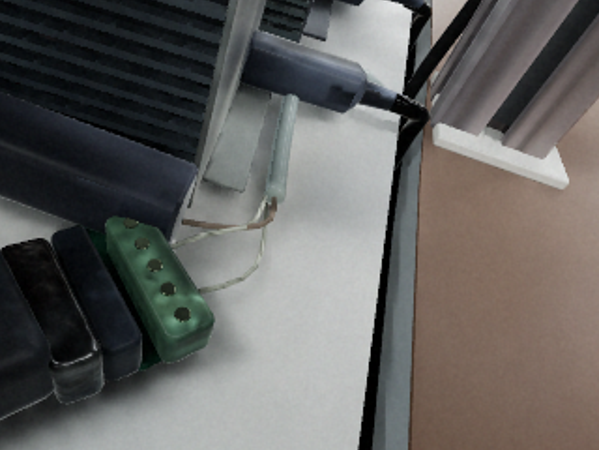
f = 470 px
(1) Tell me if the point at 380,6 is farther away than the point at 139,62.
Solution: yes
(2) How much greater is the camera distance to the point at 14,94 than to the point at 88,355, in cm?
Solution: approximately 3.2 cm
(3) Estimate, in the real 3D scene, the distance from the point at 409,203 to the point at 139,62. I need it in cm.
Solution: approximately 10.2 cm
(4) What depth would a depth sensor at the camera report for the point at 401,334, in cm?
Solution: approximately 12.0 cm
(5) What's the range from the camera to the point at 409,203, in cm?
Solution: approximately 16.6 cm
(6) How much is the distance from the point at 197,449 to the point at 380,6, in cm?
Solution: approximately 27.3 cm
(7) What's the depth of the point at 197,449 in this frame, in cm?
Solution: approximately 7.4 cm
